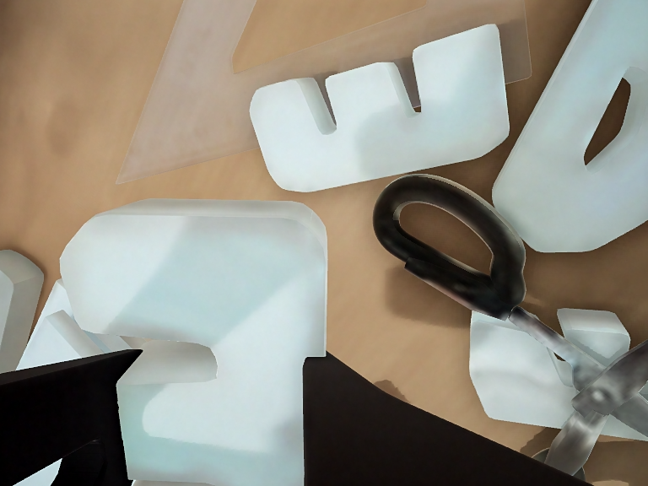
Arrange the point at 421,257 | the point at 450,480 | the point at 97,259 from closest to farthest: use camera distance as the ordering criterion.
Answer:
1. the point at 450,480
2. the point at 97,259
3. the point at 421,257

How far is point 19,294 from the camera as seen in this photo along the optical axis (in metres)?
0.195

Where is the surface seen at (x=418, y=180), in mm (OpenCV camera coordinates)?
(26, -17, 115)

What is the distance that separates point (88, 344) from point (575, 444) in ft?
0.504

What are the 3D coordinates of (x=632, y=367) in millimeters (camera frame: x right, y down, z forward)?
(73, 30, 101)

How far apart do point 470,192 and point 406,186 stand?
0.017 metres

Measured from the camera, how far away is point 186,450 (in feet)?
0.200

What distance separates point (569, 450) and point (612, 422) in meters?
0.014

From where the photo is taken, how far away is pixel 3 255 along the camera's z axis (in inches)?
7.88

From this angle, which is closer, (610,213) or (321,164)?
(610,213)

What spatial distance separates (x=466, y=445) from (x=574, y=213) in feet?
0.322

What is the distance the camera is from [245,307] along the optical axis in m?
0.056

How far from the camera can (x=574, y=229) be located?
10.4 cm

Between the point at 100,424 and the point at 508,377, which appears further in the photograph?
the point at 508,377

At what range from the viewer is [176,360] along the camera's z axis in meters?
0.064

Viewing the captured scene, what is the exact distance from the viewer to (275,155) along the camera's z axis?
0.126m

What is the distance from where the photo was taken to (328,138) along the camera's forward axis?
0.390 feet

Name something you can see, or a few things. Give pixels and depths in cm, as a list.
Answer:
- black scissors (591,382): 10.6 cm
